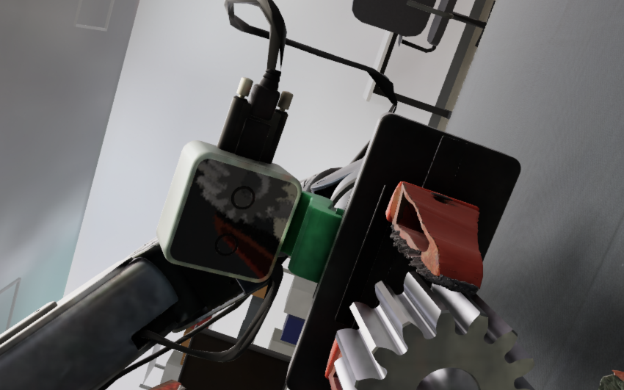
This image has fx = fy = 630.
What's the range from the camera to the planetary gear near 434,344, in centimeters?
~13.7 cm
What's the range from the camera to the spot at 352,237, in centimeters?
~22.4 cm
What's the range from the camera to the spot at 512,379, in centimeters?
~14.2 cm
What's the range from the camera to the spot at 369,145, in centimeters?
~22.5 cm
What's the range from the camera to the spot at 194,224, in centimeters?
~22.0 cm
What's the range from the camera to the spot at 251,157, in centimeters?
~23.4 cm
